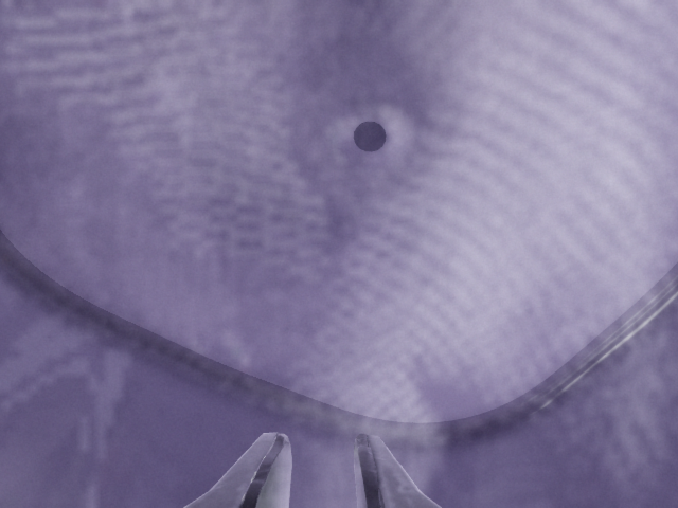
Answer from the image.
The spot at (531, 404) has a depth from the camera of 22.2 cm.
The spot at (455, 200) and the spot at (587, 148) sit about 3.6 cm from each other.
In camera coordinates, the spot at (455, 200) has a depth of 18.0 cm.
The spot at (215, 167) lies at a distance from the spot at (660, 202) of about 12.0 cm.
